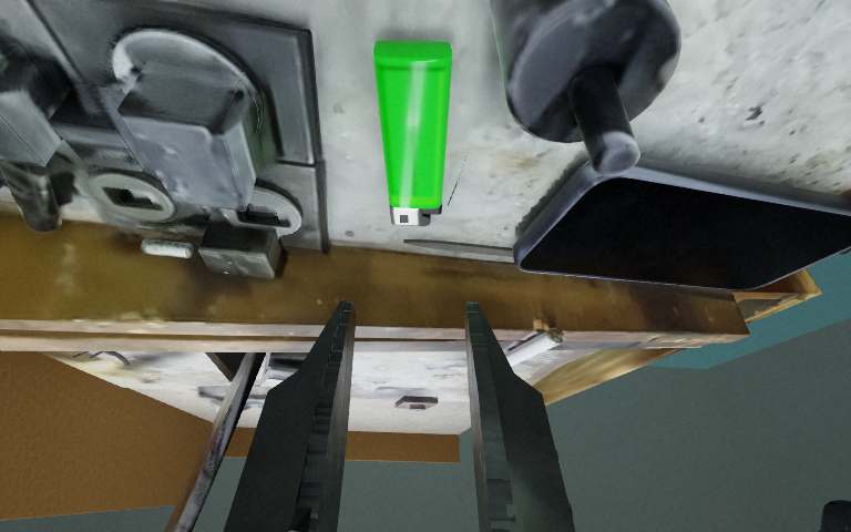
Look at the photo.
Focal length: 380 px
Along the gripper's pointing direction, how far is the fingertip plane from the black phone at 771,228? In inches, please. Around 2.4 in forward.
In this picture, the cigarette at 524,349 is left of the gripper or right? That's right.
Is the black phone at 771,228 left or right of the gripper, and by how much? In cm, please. My estimate is 16.0 cm right.
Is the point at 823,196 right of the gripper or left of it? Right for the point at 823,196.
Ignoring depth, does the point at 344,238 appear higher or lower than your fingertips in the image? The point at 344,238 is higher in the image.
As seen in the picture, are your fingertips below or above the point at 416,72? In the picture, the fingertips are below the point at 416,72.
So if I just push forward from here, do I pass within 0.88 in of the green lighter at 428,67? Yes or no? No.
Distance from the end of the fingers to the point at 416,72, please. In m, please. 0.067 m from the fingertips.
